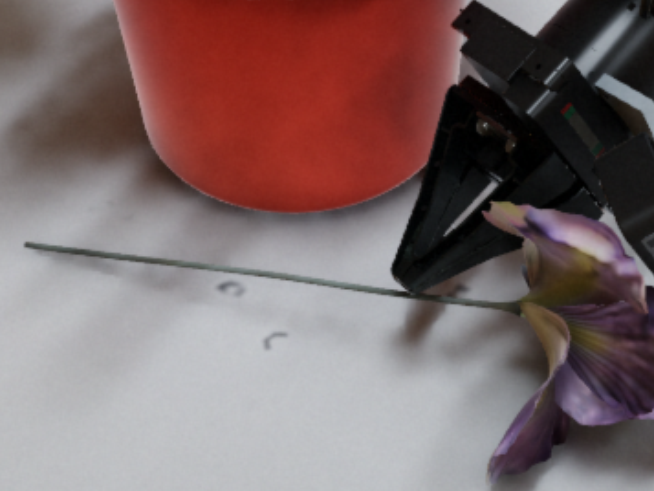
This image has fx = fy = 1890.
If you measured straight from the purple iris near [629, 369] to the point at [623, 92] with a ruler, what would you get? Measure in inches. Format: JSON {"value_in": 4.1}
the purple iris near [629, 369] further than 50 in from cam
Format: JSON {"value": false}
Nearer to camera: the point at [651, 209], or the point at [321, 81]? Format: JSON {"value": "point at [651, 209]"}
Next, the distance between the point at [321, 81] and the point at [90, 299]. Measure in inches. Format: JSON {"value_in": 5.6}
What depth would a depth sensor at the camera report for the point at [623, 92]? Measure in inches. Format: JSON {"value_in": 28.1}
